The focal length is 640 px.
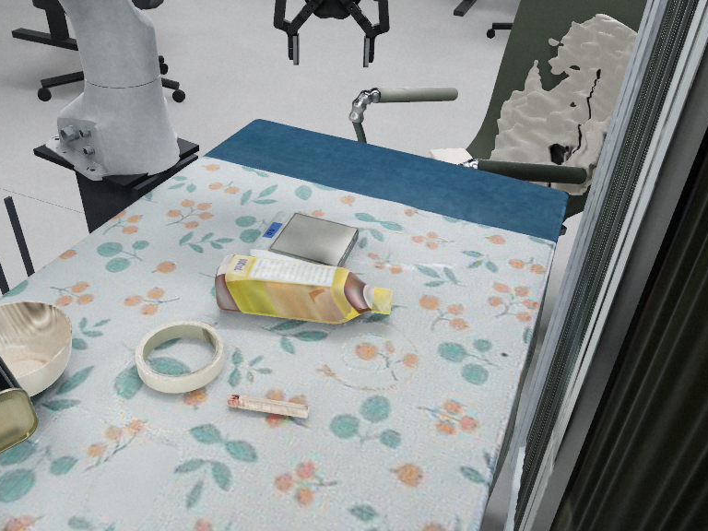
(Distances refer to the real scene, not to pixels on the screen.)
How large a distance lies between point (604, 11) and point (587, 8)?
0.158 ft

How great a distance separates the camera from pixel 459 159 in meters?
1.707

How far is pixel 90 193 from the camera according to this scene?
41.76 inches

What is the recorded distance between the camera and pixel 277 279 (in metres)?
0.742

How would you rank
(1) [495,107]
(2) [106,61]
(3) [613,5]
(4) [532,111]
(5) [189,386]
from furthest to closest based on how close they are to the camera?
(1) [495,107] > (4) [532,111] > (3) [613,5] > (2) [106,61] > (5) [189,386]

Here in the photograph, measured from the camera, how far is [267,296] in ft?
2.445

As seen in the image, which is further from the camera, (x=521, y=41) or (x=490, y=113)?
(x=490, y=113)

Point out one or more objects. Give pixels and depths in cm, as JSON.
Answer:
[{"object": "light wooden stick", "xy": [240, 404], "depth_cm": 65.3}, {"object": "yellow bottle", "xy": [275, 289], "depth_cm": 74.0}]

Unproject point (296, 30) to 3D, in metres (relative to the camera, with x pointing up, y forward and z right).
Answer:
(0.300, 0.819, -0.073)

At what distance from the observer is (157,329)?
0.717 meters

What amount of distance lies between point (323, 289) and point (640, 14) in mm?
1013

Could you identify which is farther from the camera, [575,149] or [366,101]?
[366,101]

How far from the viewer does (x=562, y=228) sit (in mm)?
1516

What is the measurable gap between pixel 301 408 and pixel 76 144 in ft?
2.129

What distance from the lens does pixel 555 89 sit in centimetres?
152.1

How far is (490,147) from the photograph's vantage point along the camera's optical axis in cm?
174.6

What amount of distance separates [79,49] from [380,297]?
22.64 inches

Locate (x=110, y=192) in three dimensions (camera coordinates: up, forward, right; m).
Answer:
(0.118, 1.032, -0.392)
